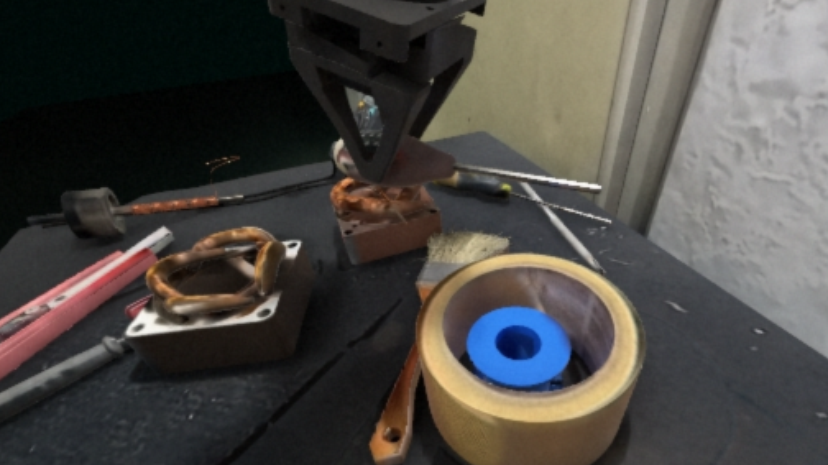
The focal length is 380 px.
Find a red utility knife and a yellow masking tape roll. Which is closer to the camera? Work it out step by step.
Red utility knife: at (12, 349), depth ≈ 23.5 cm
Yellow masking tape roll: at (492, 429), depth ≈ 14.6 cm
Comparison: 14.6 < 23.5
Answer: yellow masking tape roll
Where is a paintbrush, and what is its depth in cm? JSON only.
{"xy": [391, 416], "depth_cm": 18.6}
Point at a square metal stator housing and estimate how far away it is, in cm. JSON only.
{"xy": [247, 291], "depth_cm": 21.1}
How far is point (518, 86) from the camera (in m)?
0.446
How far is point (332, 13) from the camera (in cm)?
14.8
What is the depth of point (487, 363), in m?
0.176
